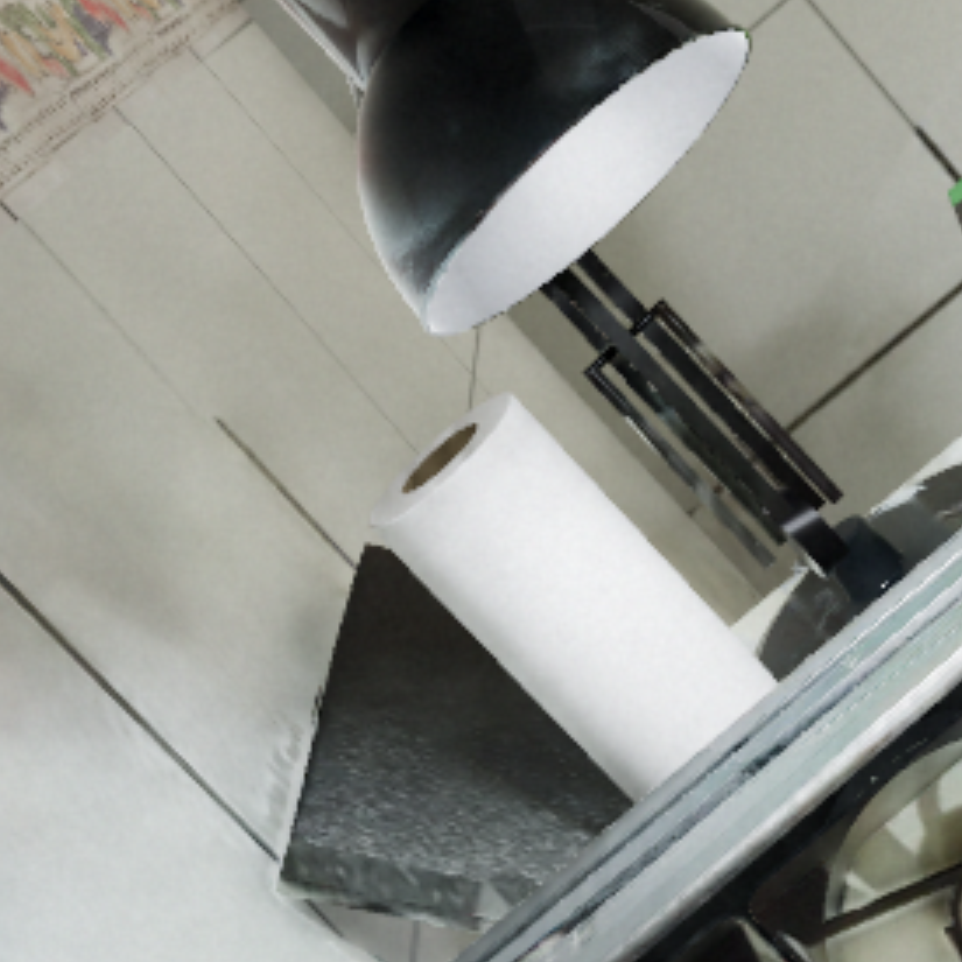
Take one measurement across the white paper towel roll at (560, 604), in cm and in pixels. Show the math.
Real span ~ 6.8 cm
Edge pixels: (500, 663), (637, 531)
Span in pixels = sqrt((637 - 500)**2 + (663 - 531)**2) = 190 px
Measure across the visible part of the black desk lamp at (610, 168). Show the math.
Real span ~ 12.2 cm
Edge pixels: (423, 327), (751, 50)
Span in pixels = sqrt((751 - 423)**2 + (327 - 50)**2) = 429 px
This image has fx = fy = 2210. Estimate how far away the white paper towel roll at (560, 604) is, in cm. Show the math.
Depth = focal length * real span / span in pixels = 2210 * 6.8 / 190 = 79.1 cm
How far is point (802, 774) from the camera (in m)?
0.64
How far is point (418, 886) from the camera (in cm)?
78.3
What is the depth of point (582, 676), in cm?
79.7
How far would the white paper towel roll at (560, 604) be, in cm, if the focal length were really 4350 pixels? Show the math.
Depth = focal length * real span / span in pixels = 4350 * 6.8 / 190 = 155.7 cm
